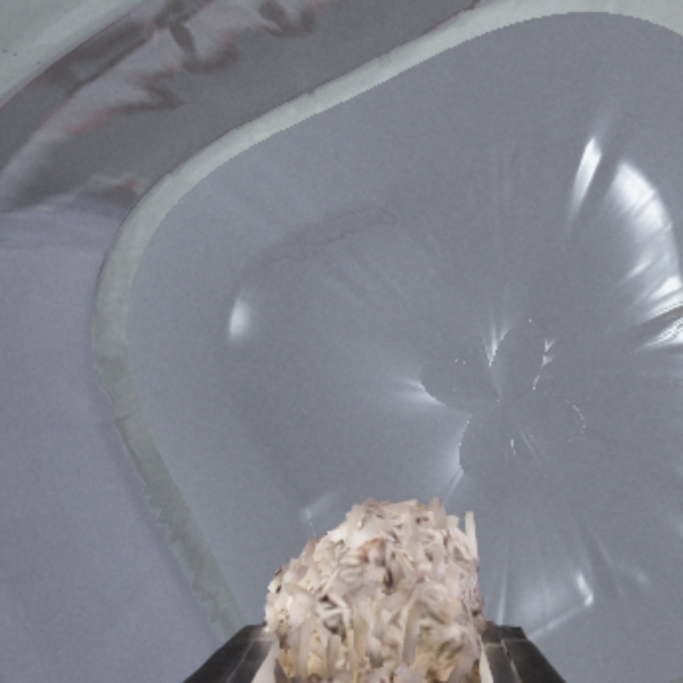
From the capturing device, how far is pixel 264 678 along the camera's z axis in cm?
12.3

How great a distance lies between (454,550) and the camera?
0.139 meters

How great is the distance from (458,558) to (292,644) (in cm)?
2.3

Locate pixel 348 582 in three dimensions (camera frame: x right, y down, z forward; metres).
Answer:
(0.001, 0.029, 0.131)

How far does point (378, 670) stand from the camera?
0.417 ft

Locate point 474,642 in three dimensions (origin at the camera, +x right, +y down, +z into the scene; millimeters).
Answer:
(16, 36, 131)

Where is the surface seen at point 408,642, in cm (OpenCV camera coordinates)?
(0.8, 3.5, 12.8)

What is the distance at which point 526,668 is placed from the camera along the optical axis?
0.391ft

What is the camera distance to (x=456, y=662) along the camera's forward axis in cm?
13.0

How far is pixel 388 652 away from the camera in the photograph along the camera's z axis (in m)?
0.128

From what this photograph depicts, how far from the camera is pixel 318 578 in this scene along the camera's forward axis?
13.3 cm

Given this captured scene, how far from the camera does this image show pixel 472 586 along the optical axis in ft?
0.448

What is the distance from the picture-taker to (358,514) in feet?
0.457
